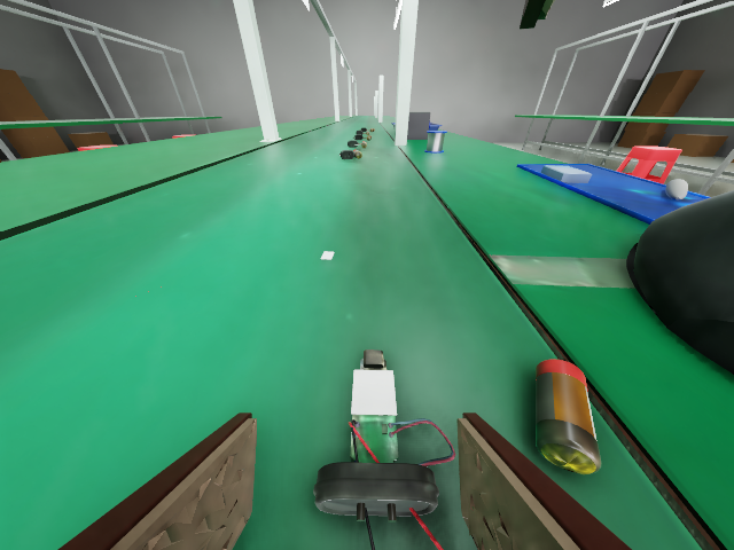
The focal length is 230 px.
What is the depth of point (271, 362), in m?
0.108
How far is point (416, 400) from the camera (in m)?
0.095
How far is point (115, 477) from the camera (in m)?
0.073
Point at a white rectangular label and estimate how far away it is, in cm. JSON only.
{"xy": [371, 399], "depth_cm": 8.9}
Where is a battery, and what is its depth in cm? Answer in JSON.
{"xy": [568, 406], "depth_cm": 7.9}
